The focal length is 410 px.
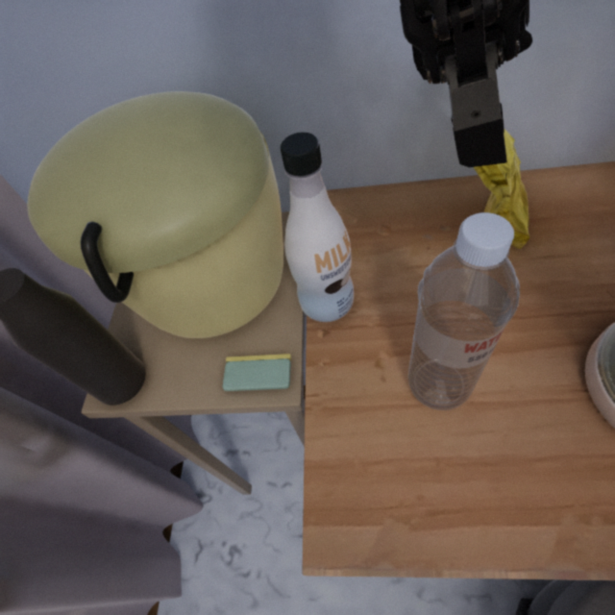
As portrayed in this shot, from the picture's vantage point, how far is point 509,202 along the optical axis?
1.531ft

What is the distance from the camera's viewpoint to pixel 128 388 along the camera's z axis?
49.1 cm

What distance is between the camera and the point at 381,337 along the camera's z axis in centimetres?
47.5

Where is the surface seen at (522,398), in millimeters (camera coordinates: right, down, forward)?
(216, 91, 415)

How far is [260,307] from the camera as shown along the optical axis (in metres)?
0.516

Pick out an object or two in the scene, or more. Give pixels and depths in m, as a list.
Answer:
- clear plastic bottle (474,294): 0.262 m
- white drink bottle (312,269): 0.406 m
- black flask (36,307): 0.366 m

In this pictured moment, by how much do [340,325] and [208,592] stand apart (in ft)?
2.841

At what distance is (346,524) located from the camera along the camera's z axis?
0.375 metres

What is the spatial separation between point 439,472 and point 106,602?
0.657m

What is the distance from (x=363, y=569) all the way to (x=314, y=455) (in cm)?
10.5

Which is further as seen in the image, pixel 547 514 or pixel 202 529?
pixel 202 529

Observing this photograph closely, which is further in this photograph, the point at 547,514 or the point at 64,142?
the point at 64,142

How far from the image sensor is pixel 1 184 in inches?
24.30

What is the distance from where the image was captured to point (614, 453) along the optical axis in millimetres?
377

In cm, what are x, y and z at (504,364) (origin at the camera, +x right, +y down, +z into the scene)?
(20.9, 6.0, 43.7)

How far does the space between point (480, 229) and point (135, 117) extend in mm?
324

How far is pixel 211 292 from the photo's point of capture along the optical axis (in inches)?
16.72
